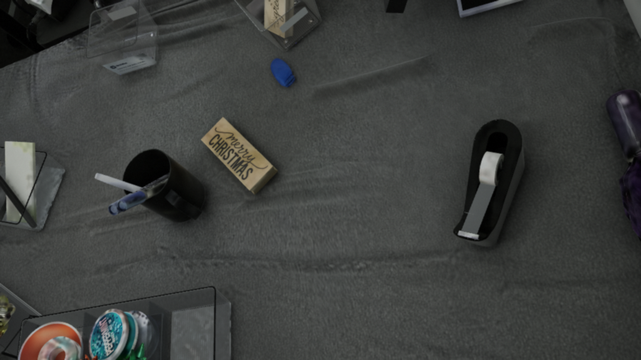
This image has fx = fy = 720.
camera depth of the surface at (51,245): 1189 mm
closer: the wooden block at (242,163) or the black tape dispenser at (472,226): The black tape dispenser
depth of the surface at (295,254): 1011 mm
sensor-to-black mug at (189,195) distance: 1059 mm
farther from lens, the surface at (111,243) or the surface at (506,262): The surface at (111,243)
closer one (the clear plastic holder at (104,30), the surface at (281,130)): The surface at (281,130)
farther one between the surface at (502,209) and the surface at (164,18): The surface at (164,18)
